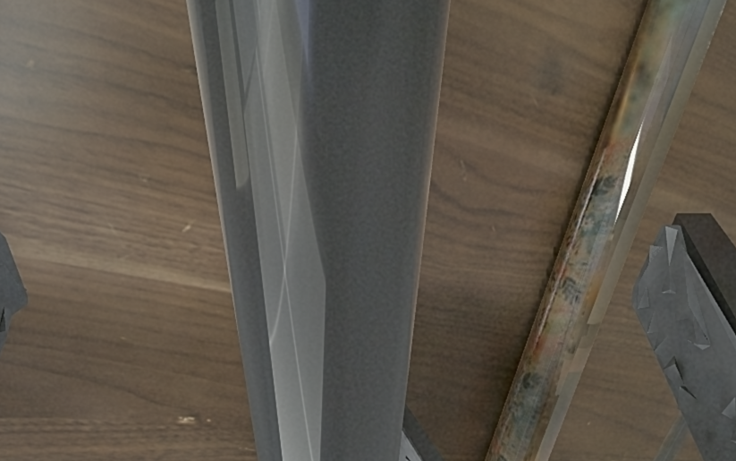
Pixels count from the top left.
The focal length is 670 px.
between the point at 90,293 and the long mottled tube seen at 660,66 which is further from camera The long mottled tube seen at 660,66
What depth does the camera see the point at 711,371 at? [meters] Approximately 0.075 m
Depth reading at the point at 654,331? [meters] Approximately 0.088 m
